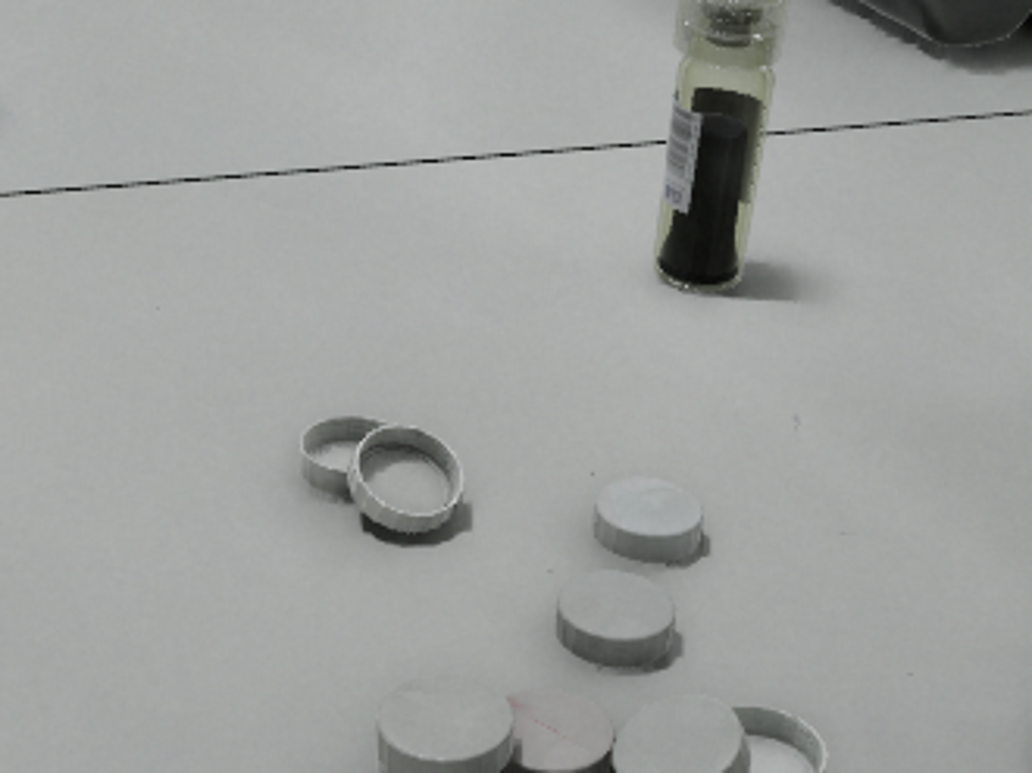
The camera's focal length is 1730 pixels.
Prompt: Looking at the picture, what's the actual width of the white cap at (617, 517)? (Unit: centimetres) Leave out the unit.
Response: 3.8

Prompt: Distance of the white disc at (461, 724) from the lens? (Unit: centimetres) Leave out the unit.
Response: 49.2

